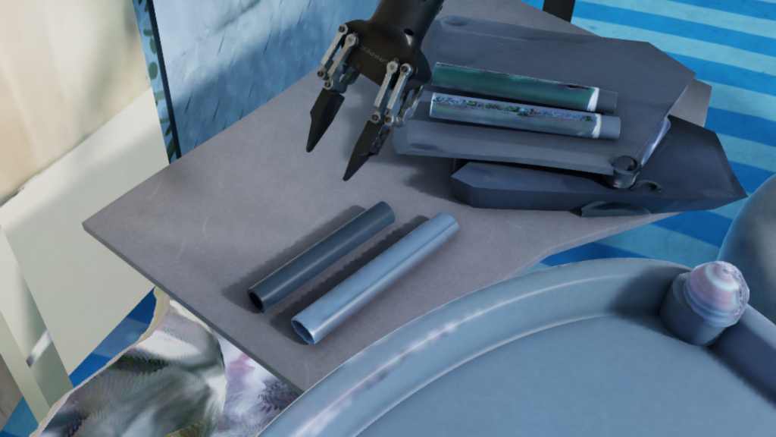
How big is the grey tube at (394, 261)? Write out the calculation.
Real span ~ 20.1 cm
Edges: (298, 334), (453, 218)
Span in the image = sqrt((453 - 298)**2 + (334 - 218)**2) = 194 px
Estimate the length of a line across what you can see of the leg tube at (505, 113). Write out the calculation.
Real span ~ 20.1 cm
Edges: (431, 104), (619, 129)
Span in the image = sqrt((619 - 431)**2 + (129 - 104)**2) = 190 px
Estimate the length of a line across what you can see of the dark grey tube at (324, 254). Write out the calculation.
Real span ~ 17.3 cm
Edges: (252, 303), (391, 209)
Span in the image = sqrt((391 - 252)**2 + (303 - 209)**2) = 168 px
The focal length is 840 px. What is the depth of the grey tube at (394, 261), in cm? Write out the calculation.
Depth = focal length * real span / span in the image = 840 * 20.1 / 194 = 87.0 cm
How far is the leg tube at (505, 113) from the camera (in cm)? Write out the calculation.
Depth = focal length * real span / span in the image = 840 * 20.1 / 190 = 88.9 cm
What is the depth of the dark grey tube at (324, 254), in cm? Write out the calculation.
Depth = focal length * real span / span in the image = 840 * 17.3 / 168 = 86.5 cm
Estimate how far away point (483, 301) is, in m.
0.417
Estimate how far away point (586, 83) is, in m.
0.977
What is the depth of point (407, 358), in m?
0.391
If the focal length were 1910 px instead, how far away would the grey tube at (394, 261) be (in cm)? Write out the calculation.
Depth = focal length * real span / span in the image = 1910 * 20.1 / 194 = 197.9 cm
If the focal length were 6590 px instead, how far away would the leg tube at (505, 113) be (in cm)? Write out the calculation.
Depth = focal length * real span / span in the image = 6590 * 20.1 / 190 = 697.2 cm
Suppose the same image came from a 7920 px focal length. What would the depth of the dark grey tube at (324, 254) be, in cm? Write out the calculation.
Depth = focal length * real span / span in the image = 7920 * 17.3 / 168 = 815.6 cm
